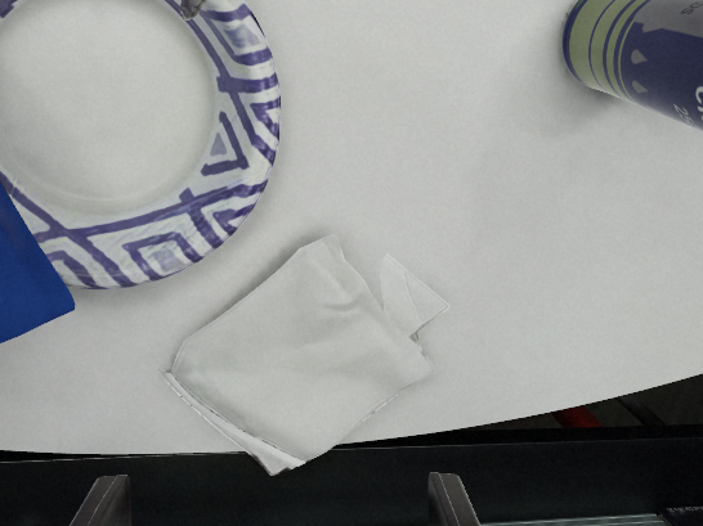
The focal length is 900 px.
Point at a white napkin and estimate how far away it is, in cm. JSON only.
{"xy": [301, 358], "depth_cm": 46.1}
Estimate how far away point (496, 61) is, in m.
0.429
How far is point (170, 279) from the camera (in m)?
0.439
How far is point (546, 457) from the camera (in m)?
0.534
